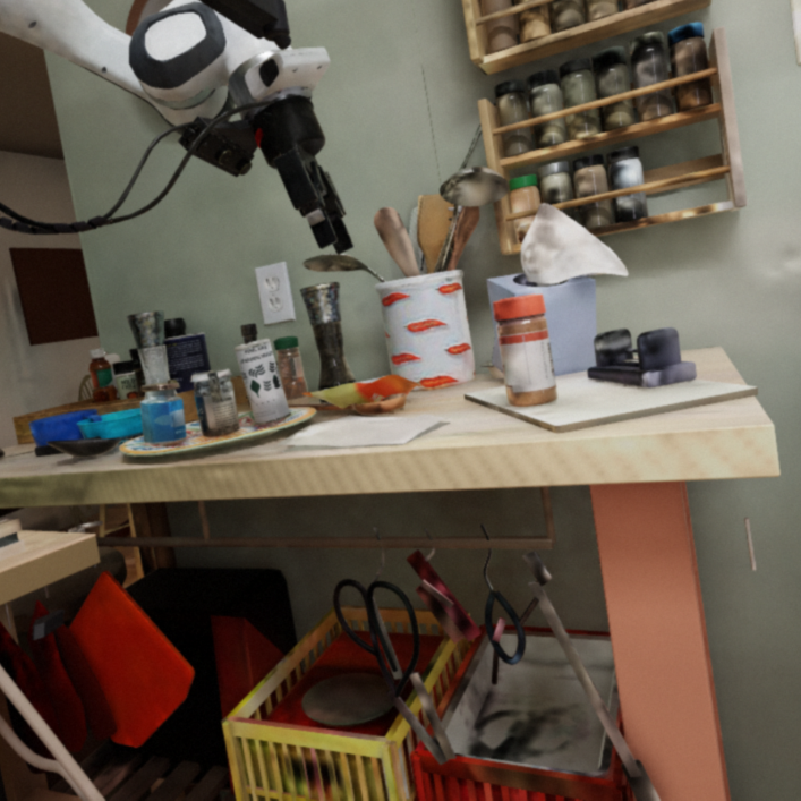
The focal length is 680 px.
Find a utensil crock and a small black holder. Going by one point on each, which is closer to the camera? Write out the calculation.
Utensil crock: at (410, 334), depth ≈ 105.1 cm
Small black holder: at (611, 349), depth ≈ 81.7 cm
Compare the depths: 81.7 < 105.1
Closer: small black holder
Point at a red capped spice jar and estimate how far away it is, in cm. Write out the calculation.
Position in the image: (513, 339)
Edge pixels: (520, 317), (533, 405)
Span in pixels = sqrt((533 - 520)^2 + (405 - 317)^2) = 89 px
Physical span ≈ 9.5 cm
Distance = focal length * physical span / span in pixels = 680 * 9.5 / 89 = 72.6 cm
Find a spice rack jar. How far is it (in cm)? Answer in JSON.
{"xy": [646, 54], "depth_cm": 93.6}
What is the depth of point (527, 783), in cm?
76.4
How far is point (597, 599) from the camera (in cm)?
113.7
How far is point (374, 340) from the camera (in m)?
1.25
